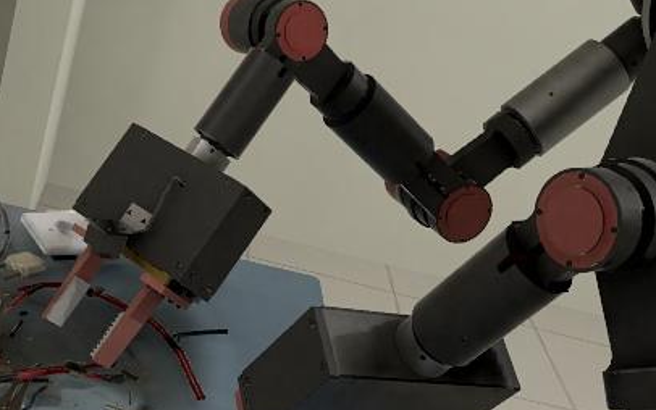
[request] I need to know: is the red wire at (193, 381) nearer the camera than pixel (503, 125) is? (yes/no)
[reply] yes
[request] Which one is more distant from the lens: pixel (323, 75) or pixel (396, 407)?
[reply] pixel (323, 75)
[request] How far does the camera sit from pixel (401, 175), in cm? Number only.
[reply] 96.3
[request] From this vantage point, how far off is pixel (640, 289), in cm? Number only.
[reply] 52.9
[request] Along the viewing direction, how far away is pixel (340, 389), in cm? Number only.
[reply] 57.0
